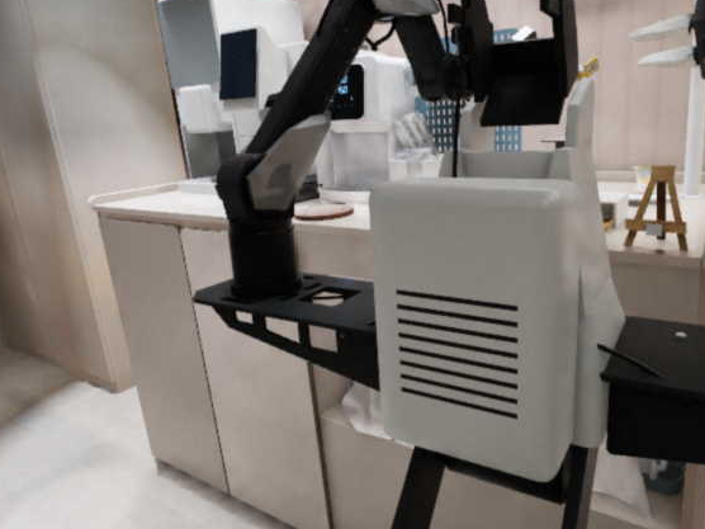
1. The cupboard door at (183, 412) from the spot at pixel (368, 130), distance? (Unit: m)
Somewhere around 1.03m.
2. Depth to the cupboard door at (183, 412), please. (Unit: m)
Close to 1.70m.
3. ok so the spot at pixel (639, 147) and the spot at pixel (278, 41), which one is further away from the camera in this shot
The spot at pixel (278, 41), I'd say.
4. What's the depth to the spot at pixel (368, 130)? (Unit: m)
1.32m, roughly.
